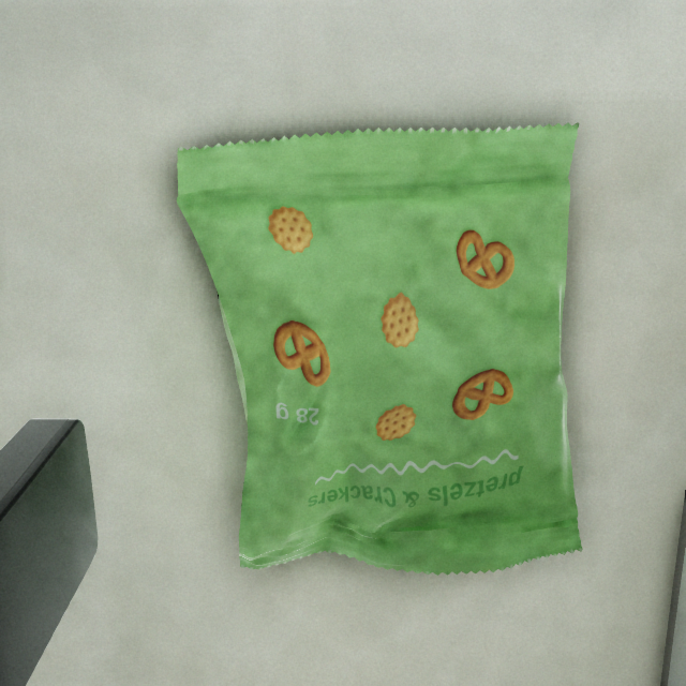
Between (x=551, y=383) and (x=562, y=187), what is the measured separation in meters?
0.045

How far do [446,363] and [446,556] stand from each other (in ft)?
0.157

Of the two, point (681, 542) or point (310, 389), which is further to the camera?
point (681, 542)

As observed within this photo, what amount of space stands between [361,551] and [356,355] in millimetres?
52

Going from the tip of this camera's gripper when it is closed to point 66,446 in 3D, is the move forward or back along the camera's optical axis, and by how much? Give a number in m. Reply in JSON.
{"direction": "back", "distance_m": 0.023}

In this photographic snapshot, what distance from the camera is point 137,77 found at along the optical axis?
5.96 inches

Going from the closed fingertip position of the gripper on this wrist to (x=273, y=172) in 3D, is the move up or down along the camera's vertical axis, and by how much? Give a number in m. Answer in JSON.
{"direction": "up", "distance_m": 0.050}

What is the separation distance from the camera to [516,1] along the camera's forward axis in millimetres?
165

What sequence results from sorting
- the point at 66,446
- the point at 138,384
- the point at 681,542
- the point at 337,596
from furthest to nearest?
the point at 681,542 > the point at 337,596 > the point at 138,384 > the point at 66,446

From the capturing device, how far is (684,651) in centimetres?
22.6

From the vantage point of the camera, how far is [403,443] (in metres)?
0.158

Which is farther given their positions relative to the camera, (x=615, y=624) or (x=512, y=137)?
(x=615, y=624)

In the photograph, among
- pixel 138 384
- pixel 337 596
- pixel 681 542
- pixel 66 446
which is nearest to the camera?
pixel 66 446

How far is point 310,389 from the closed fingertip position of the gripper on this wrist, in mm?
34

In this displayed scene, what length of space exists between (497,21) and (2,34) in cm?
10.1

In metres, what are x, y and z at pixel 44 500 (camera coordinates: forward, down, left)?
(0.091, 0.019, 0.036)

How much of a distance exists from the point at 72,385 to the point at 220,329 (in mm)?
34

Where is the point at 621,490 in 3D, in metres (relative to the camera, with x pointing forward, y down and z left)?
(0.213, 0.041, -0.078)

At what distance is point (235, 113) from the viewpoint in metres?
0.158

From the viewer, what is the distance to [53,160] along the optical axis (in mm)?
152

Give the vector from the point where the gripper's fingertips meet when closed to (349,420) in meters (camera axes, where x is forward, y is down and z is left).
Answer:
(0.033, 0.000, 0.006)

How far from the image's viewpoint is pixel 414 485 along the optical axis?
163mm

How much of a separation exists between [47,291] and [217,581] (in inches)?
3.27

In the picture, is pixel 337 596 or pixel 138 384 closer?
pixel 138 384

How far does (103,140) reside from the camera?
154mm

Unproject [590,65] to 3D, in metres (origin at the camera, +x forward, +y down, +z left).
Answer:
(0.173, -0.063, -0.056)

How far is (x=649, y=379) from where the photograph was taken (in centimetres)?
20.4
